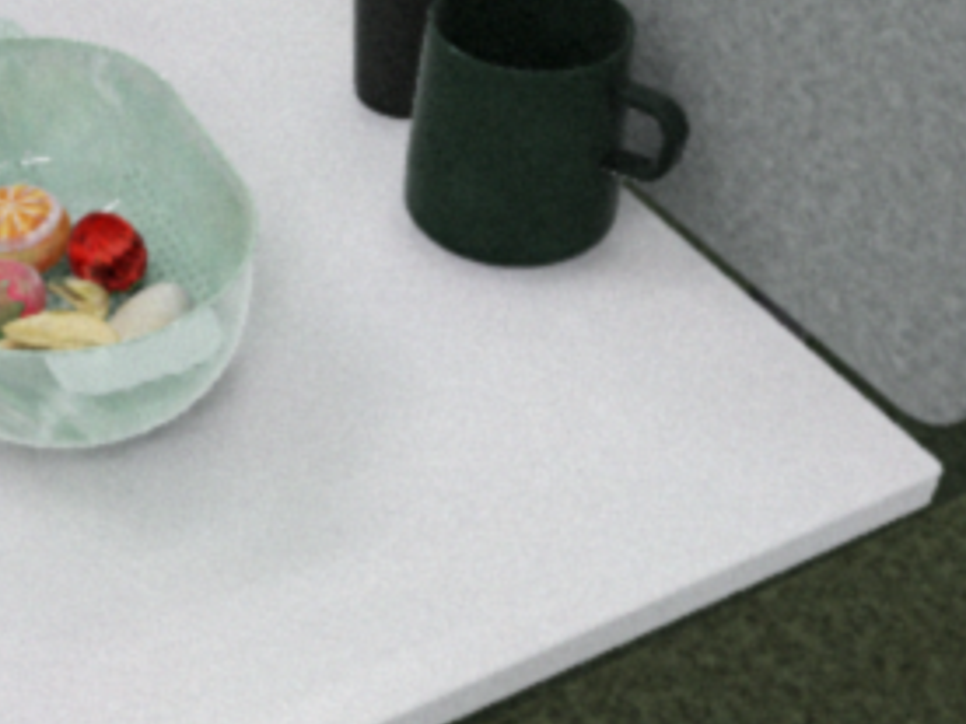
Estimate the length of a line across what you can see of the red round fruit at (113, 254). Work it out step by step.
Actual span ≈ 4.4 cm
Edges: (70, 231), (145, 272)
Apparent span = √((145 - 70)² + (272 - 231)²) = 85 px
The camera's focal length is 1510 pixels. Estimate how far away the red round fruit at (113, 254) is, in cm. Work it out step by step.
Depth = focal length × actual span / apparent span = 1510 × 4.4 / 85 = 78.2 cm
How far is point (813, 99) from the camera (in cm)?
72.8
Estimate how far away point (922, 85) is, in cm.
66.5
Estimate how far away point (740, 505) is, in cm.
69.2
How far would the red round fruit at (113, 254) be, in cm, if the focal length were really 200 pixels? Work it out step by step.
Depth = focal length × actual span / apparent span = 200 × 4.4 / 85 = 10.4 cm
